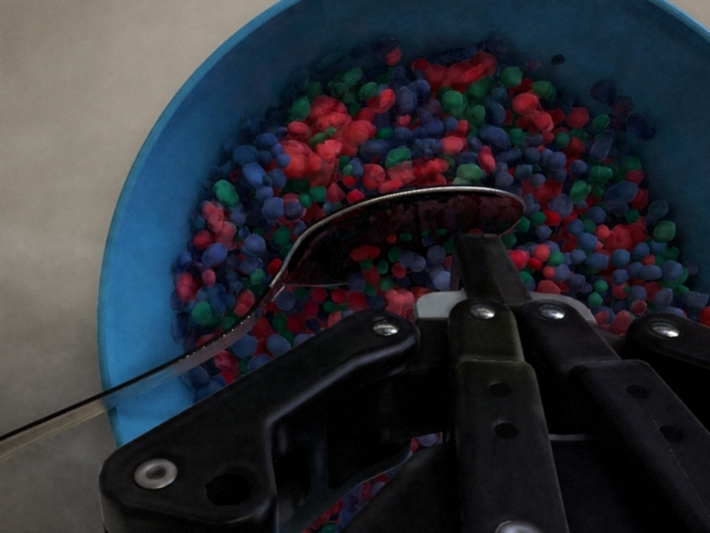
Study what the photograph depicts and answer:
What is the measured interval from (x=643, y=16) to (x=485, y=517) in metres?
0.137

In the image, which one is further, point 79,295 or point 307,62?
point 79,295

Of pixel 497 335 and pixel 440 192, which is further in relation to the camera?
pixel 440 192

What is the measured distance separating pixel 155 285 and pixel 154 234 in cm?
1.3

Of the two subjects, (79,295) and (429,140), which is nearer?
(429,140)

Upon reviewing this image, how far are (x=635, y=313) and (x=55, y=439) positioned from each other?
182 mm

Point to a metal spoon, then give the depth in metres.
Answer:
(320,258), 0.184 metres

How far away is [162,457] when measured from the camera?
0.089 m

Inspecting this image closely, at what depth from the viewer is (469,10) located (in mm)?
175

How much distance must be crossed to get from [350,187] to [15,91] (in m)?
0.116

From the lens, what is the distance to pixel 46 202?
0.221m

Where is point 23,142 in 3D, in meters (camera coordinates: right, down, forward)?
(-0.106, -0.040, 0.220)

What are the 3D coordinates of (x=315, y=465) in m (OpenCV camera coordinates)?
(-0.006, 0.031, 0.108)

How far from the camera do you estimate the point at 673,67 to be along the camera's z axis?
0.171 metres

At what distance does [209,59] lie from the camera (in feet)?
0.514

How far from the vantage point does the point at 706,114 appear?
0.175 meters

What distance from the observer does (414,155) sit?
181 mm

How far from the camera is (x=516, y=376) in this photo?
0.099 m
